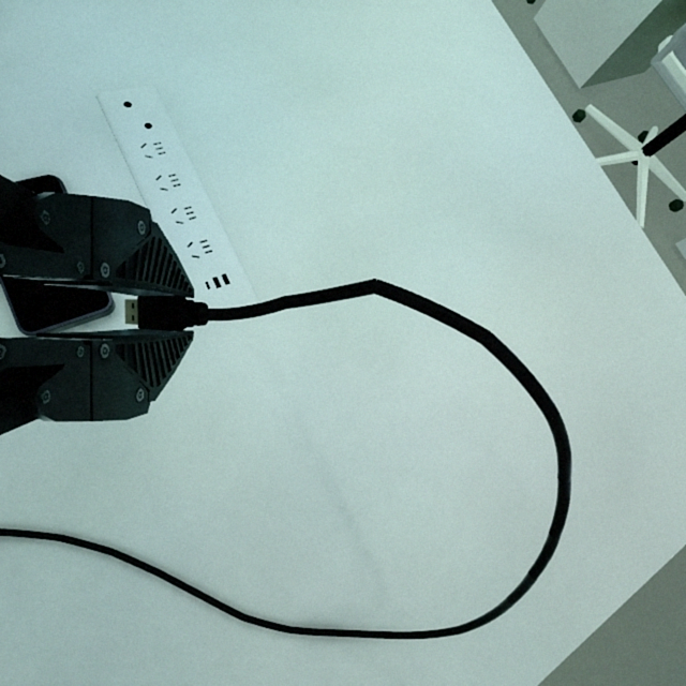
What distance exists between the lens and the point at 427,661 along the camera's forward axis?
39.4 centimetres

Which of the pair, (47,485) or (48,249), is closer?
(48,249)

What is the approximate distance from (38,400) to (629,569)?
591mm

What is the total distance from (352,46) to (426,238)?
0.300 m

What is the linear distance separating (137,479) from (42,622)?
118mm

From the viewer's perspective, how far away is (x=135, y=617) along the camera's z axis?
0.346m

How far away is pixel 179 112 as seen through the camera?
0.489 metres

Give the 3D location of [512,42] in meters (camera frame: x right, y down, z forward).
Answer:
(0.273, -0.483, 0.687)

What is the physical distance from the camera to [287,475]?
1.339ft

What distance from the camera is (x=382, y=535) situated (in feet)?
1.363

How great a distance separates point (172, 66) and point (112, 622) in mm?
572

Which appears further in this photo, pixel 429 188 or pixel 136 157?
pixel 429 188

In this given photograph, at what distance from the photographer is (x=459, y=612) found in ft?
1.358

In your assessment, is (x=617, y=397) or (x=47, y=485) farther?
(x=617, y=397)

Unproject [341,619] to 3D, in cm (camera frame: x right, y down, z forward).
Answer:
(-0.1, 24.9, 38.5)

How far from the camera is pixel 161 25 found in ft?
1.694

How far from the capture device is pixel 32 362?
0.101m
